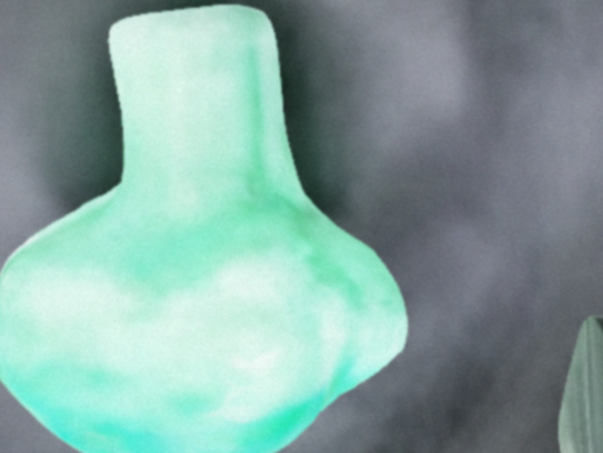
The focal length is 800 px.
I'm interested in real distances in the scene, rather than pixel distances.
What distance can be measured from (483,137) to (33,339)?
0.261 ft

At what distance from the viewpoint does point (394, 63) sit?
0.411 ft

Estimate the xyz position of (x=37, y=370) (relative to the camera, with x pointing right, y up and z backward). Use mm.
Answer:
(-30, -16, -90)

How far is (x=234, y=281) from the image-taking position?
88 millimetres

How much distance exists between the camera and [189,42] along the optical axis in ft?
0.307

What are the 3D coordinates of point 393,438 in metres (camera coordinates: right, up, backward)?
(0.018, -0.042, -0.161)

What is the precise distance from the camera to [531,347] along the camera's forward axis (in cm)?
15.0

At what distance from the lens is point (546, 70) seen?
4.98 inches

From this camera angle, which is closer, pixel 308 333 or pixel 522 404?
pixel 308 333

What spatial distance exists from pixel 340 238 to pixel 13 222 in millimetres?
57

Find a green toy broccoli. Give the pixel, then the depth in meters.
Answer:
(196, 344), 0.086 meters

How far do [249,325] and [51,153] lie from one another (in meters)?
0.054

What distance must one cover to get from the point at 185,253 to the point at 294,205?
0.064ft

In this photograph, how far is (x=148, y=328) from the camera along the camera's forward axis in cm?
8.8

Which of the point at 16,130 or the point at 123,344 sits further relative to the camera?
the point at 16,130

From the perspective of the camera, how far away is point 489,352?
0.152 meters

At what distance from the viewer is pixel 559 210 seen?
138 millimetres

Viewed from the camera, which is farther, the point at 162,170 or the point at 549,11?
the point at 549,11
